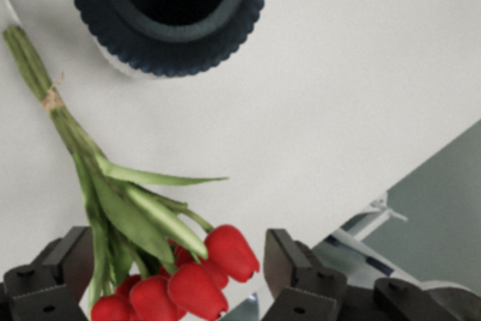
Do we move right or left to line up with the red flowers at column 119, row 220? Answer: Left.
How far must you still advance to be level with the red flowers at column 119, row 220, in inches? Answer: 4.6 inches.
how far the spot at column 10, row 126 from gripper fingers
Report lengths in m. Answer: 0.268 meters.
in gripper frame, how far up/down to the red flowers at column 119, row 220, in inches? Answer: 1.2 inches down.
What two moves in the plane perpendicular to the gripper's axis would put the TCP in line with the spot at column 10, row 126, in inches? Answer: 6.3 inches left, 1.2 inches up.
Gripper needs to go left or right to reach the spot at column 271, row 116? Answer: Right.
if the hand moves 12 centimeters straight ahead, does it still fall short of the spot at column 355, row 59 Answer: Yep.
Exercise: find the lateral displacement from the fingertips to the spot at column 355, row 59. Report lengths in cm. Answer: 18.1 centimeters right.
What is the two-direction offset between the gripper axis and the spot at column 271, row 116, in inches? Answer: 3.6 inches right, 1.4 inches up.
